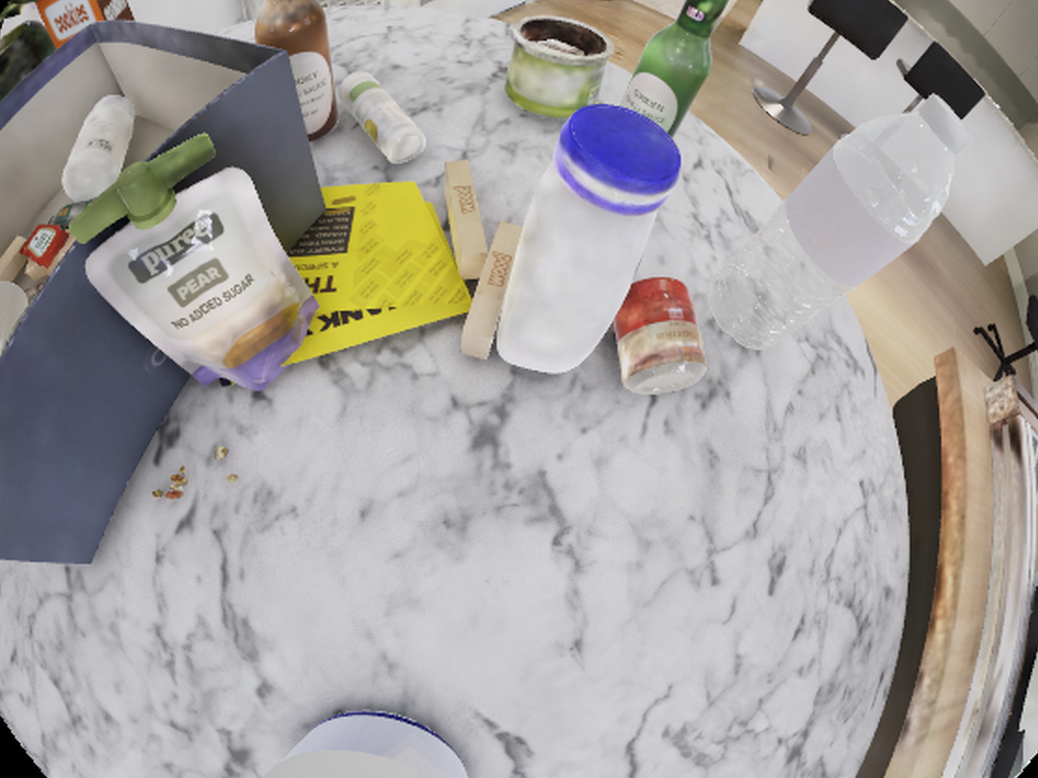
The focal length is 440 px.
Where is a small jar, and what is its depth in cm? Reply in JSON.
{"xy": [652, 341], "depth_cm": 21.0}
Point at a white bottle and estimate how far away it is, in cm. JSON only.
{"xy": [583, 274], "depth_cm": 14.6}
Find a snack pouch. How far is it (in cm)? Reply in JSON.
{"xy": [201, 304], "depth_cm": 14.6}
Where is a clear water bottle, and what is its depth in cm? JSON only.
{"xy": [787, 281], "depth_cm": 20.7}
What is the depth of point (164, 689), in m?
0.130
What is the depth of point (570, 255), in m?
0.142
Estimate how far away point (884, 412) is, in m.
0.281
